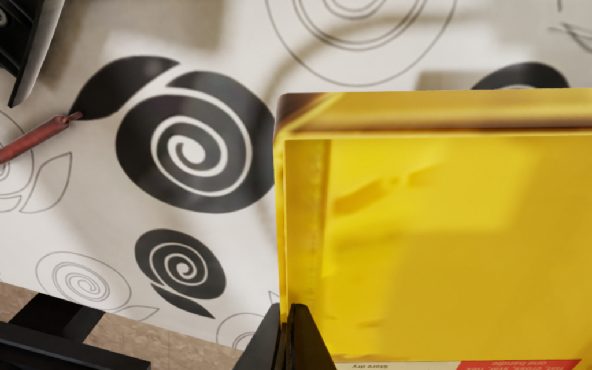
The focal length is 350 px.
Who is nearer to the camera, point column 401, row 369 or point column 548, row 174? point column 548, row 174
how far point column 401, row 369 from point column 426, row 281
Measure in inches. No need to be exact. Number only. 2
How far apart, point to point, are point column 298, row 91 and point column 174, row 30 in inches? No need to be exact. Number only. 2
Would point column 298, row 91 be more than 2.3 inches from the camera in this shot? Yes
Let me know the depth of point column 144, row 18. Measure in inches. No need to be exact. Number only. 5
